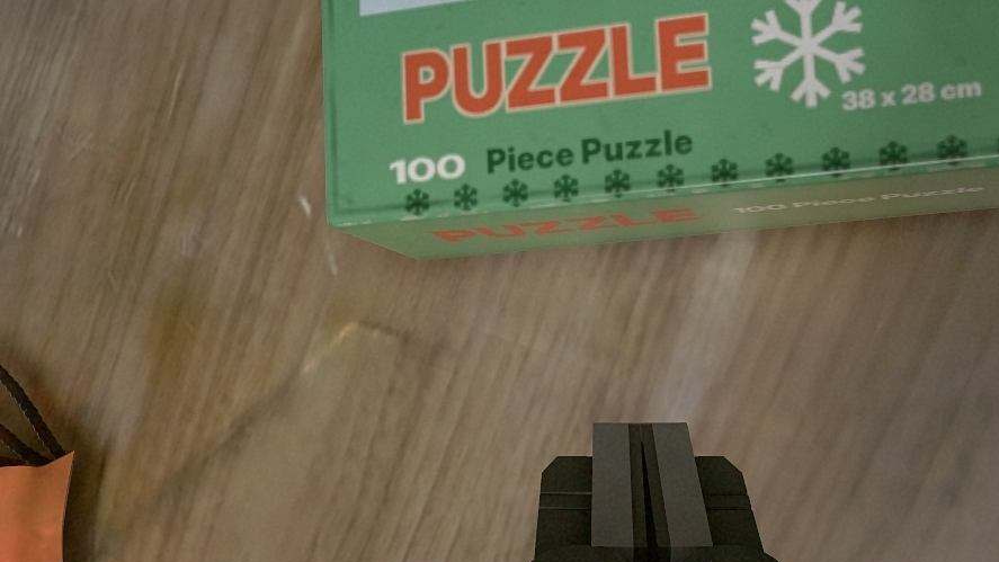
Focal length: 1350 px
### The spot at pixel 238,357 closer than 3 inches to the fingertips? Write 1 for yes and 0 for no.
0

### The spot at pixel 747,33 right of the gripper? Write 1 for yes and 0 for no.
1

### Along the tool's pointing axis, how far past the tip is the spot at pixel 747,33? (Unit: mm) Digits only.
104

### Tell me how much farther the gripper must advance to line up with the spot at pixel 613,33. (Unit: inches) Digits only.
4.4

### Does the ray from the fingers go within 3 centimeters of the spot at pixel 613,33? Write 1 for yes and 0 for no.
0

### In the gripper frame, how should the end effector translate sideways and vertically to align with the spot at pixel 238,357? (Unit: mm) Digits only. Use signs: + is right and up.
(-98, -44)

